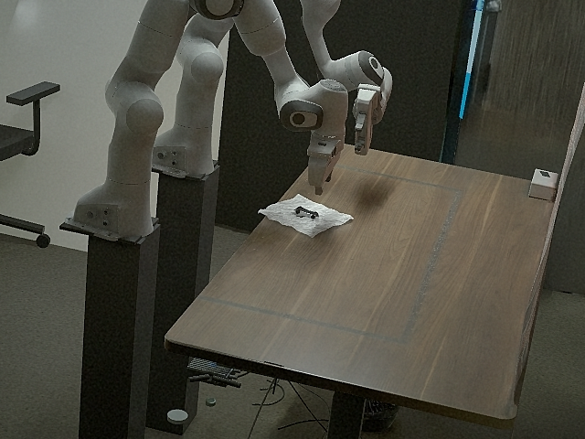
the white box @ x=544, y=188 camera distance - 3.6 metres
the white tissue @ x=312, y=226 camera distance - 3.2 metres
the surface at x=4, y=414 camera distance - 3.8 metres
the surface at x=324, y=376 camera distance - 2.5 metres
